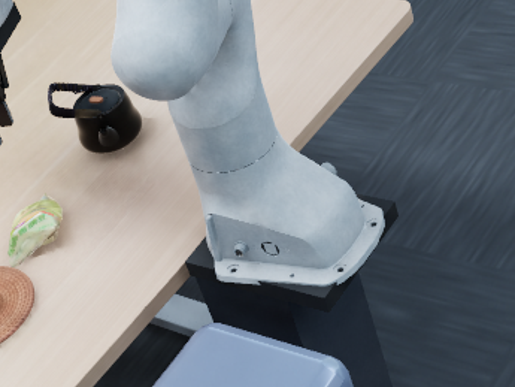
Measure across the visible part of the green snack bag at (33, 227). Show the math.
Real span ≈ 8.8 cm
Opposite edges: (9, 246), (60, 208)
Span in pixels = √((60 - 9)² + (246 - 208)²) = 64 px
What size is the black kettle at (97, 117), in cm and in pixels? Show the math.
Real span ≈ 12.4 cm
Opposite edges: (58, 117), (141, 119)
Span in pixels = √((141 - 58)² + (119 - 117)²) = 83 px
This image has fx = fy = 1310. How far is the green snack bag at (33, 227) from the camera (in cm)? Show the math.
Depth = focal length × real span / span in pixels = 1310 × 8.8 / 64 = 180.1 cm
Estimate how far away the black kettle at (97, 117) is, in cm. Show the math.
Depth = focal length × real span / span in pixels = 1310 × 12.4 / 83 = 195.7 cm
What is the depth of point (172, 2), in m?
1.326
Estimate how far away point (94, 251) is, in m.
1.736
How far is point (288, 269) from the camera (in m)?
1.548
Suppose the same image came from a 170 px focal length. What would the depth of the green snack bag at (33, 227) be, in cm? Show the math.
Depth = focal length × real span / span in pixels = 170 × 8.8 / 64 = 23.4 cm
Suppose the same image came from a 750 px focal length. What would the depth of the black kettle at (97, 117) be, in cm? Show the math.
Depth = focal length × real span / span in pixels = 750 × 12.4 / 83 = 112.0 cm
